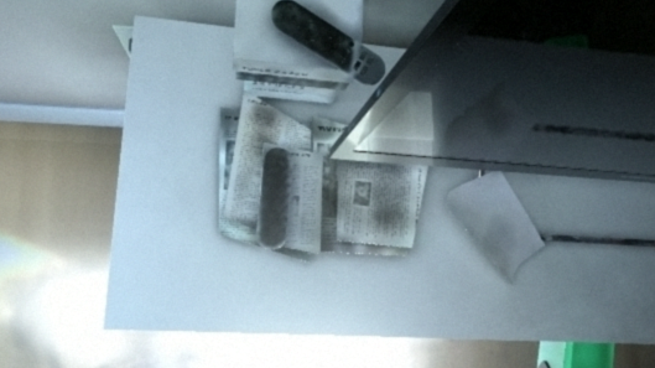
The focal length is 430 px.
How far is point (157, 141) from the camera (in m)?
0.613
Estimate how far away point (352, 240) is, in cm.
61.4
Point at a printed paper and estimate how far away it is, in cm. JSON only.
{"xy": [228, 224], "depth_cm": 60.3}
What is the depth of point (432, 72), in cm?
34.7
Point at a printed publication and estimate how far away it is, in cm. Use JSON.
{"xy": [253, 124], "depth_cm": 61.0}
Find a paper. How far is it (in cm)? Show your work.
Location: (500, 207)
Edges: (476, 241), (521, 204)
Span in pixels = sqrt((521 - 476)**2 + (241 - 204)**2) = 58 px
Actual span ~ 9.2 cm
Distance from the camera = focal length * actual span / span in pixels = 430 * 9.2 / 58 = 68.2 cm
